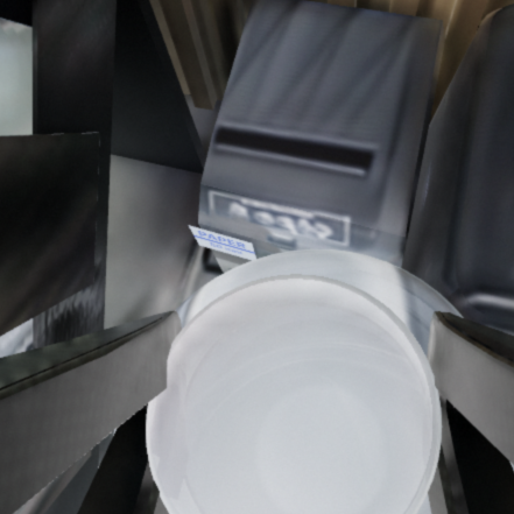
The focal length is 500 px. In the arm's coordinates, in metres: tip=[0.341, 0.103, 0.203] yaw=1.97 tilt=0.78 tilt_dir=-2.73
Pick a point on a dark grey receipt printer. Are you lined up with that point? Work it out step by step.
Dark grey receipt printer: at (345, 127)
Spot straight below the gripper: (311, 423)
Error right in the image ≈ 0.018 m
Error up in the image ≈ 0.152 m
Image right, in the arm's axes = (cos(yaw), sin(yaw)) = (cos(1.97), sin(1.97)) = (-0.389, 0.921)
Image up, in the arm's axes = (-sin(yaw), cos(yaw)) = (-0.921, -0.389)
Move = error right × image right + error up × image up = 0.018 × (-0.389, 0.921) + 0.152 × (-0.921, -0.389) = (-0.147, -0.043) m
Target = tip + move = (0.341, 0.103) + (-0.147, -0.043) = (0.194, 0.060) m
Length of the move = √((-0.147)² + (-0.043)²) = 0.153 m
Lined up (within 0.02 m)? 0.153 ≥ 0.02, so no
